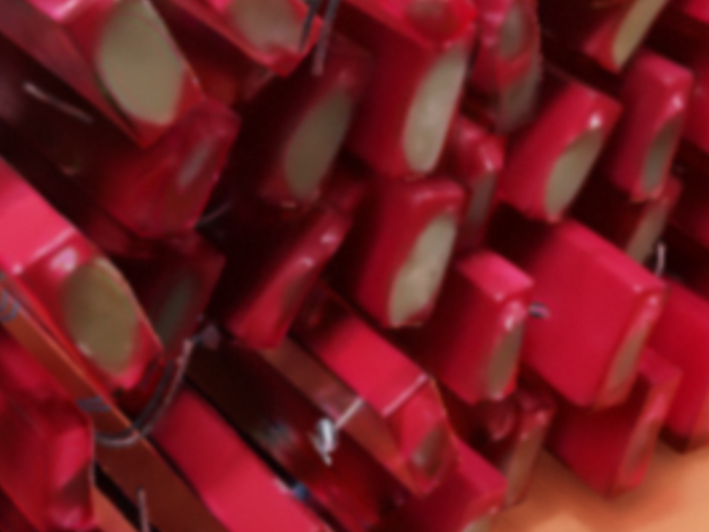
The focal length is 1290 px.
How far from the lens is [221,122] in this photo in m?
0.250

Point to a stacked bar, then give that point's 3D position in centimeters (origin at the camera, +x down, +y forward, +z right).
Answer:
(358, 393), at (2.9, 29.7, 0.1)

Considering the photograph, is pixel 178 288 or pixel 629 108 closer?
pixel 178 288

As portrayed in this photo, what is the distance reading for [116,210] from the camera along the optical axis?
25.5 cm

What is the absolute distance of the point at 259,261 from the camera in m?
0.286

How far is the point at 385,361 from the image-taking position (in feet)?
0.987

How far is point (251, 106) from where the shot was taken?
27.5 centimetres

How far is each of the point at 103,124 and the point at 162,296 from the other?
38mm

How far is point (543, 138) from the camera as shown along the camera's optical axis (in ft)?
1.057

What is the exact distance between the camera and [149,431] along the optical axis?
0.945 feet

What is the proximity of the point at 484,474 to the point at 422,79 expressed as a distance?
112mm

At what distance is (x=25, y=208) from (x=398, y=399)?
107 millimetres

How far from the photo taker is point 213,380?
40.0 centimetres

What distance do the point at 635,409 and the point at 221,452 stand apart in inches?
5.12

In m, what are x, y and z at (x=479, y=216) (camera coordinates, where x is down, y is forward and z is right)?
(-0.013, 0.323, 0.031)

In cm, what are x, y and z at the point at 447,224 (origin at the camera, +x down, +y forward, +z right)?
(-1.0, 29.6, 2.1)
